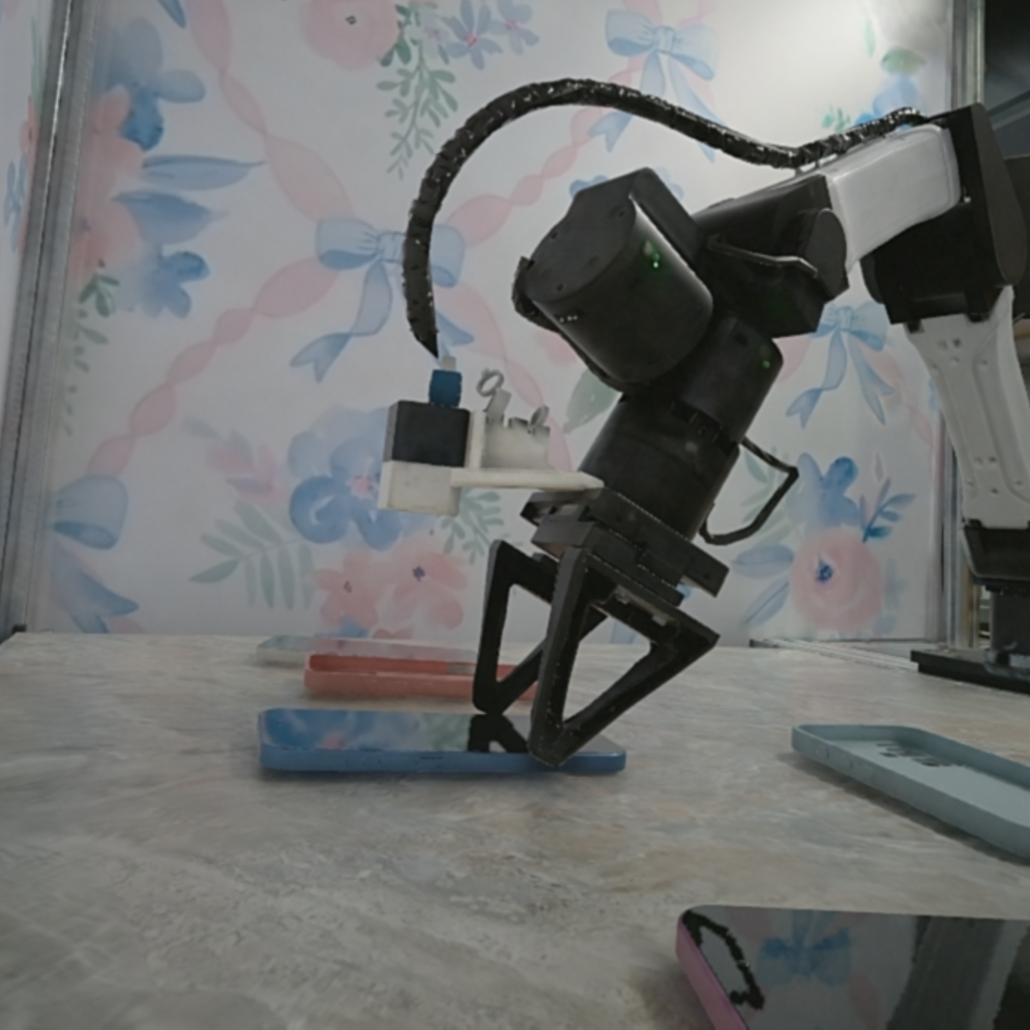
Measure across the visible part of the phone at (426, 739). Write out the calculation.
True size ≈ 14.7 cm
Edge pixels: (256, 738), (615, 742)
Size in pixels = √((615 - 256)² + (742 - 738)²) = 359 px
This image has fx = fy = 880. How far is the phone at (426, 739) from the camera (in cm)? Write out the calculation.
Distance = focal length · true size / size in pixels = 880 · 14.7 / 359 = 36.0 cm
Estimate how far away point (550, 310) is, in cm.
35.9
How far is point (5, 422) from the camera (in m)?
0.69
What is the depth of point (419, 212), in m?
0.34
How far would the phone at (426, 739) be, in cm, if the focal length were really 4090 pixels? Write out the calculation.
Distance = focal length · true size / size in pixels = 4090 · 14.7 / 359 = 167.5 cm
